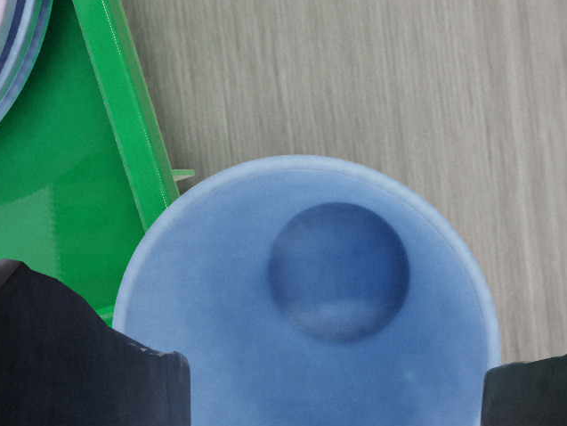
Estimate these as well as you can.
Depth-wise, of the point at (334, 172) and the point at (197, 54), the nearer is the point at (334, 172).
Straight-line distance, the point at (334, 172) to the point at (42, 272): 0.186 metres.
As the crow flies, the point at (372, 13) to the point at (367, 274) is 0.102 metres.
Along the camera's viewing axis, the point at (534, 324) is 0.275 metres out.
